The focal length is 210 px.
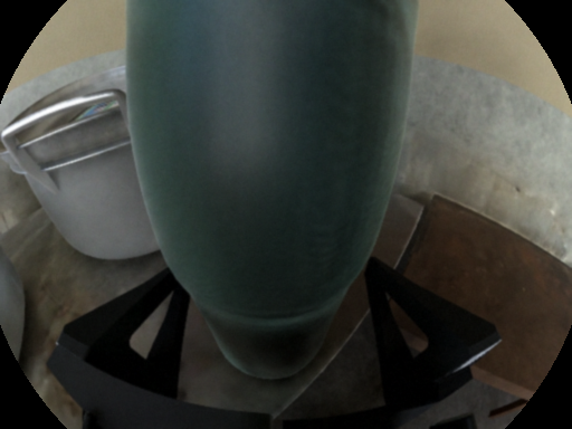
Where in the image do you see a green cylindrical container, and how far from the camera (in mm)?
(321, 115), 25 mm

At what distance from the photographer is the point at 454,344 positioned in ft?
0.132

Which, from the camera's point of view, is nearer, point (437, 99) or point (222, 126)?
point (222, 126)

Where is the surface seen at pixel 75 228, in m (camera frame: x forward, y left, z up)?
(0.121, 0.188, -0.012)

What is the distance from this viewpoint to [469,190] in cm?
55.1

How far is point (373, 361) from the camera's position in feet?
2.679

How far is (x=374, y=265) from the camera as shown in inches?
3.95

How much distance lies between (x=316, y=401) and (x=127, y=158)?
3.487ft

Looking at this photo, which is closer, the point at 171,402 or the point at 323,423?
the point at 171,402

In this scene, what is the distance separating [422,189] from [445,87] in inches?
15.49

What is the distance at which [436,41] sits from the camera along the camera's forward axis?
1.322 ft

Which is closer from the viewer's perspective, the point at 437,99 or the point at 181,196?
the point at 181,196

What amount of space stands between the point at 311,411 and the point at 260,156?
3.485 feet

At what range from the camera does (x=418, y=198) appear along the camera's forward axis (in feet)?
2.360

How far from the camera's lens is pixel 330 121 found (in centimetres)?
2.6

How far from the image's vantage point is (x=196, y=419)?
2.6 cm

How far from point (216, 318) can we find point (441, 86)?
2.710 ft

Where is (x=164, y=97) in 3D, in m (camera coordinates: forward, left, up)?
(0.024, 0.018, 0.017)
